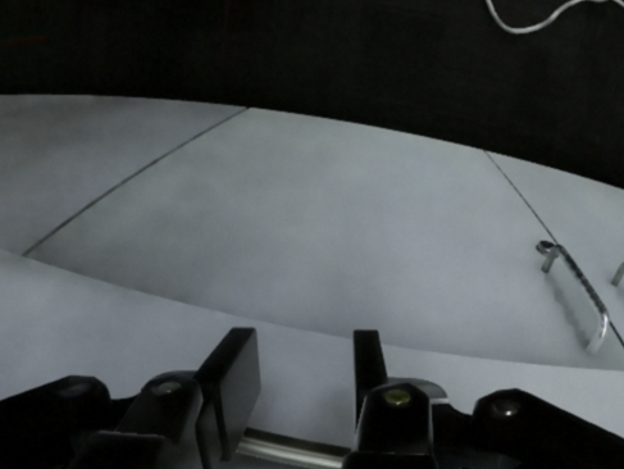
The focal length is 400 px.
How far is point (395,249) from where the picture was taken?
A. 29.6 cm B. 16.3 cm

A.

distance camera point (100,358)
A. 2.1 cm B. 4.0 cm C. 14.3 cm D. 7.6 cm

C.

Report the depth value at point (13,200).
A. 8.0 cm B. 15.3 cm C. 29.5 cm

C.

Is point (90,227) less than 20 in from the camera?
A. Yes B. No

A.

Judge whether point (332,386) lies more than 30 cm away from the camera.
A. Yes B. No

B.

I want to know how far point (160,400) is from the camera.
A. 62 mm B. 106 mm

A.

